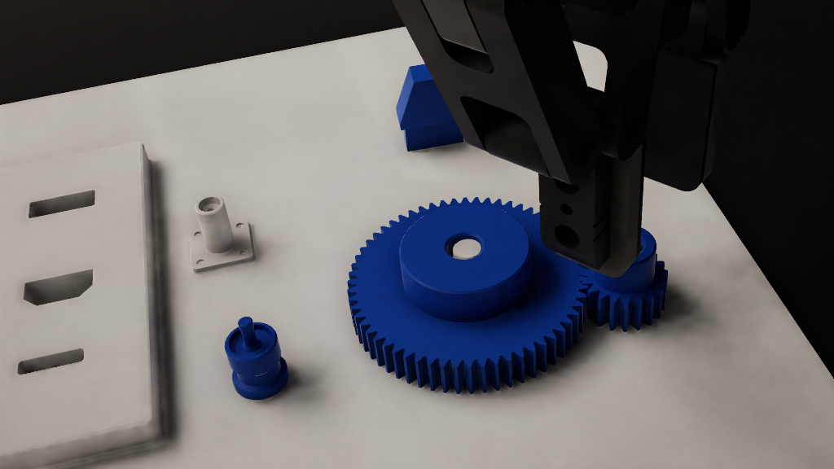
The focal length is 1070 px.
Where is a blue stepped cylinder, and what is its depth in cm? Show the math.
Position in the image: (251, 339)
Opposite edges: (229, 364), (280, 351)
Size in pixels = √((280 − 229)² + (364 − 351)²) = 53 px
True size ≈ 1.3 cm
Depth = focal length × true size ÷ size in pixels = 1070 × 1.3 ÷ 53 = 26.2 cm
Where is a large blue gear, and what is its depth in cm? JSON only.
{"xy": [425, 309], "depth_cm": 26.9}
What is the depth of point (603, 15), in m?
0.20
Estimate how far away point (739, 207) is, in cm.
31.3
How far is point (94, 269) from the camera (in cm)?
29.7
